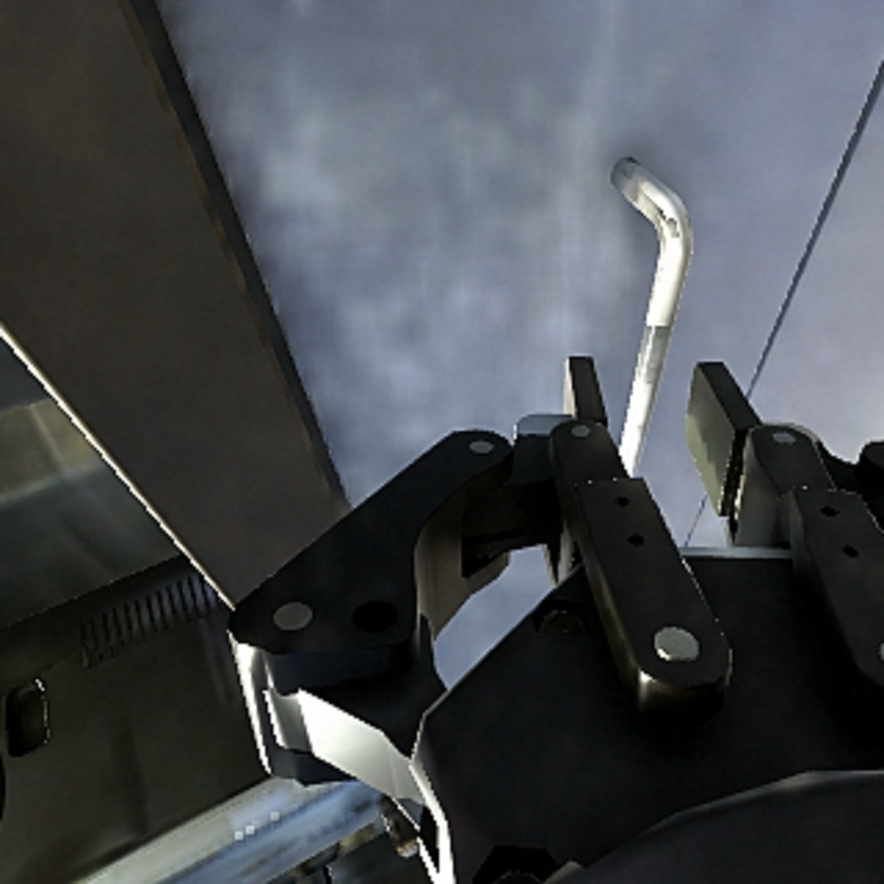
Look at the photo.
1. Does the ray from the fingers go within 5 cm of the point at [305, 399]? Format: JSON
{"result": false}
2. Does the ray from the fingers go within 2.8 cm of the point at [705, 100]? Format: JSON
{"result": false}
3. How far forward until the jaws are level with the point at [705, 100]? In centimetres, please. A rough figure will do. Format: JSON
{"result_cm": 2}
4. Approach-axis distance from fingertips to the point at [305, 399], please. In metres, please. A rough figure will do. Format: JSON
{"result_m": 0.01}
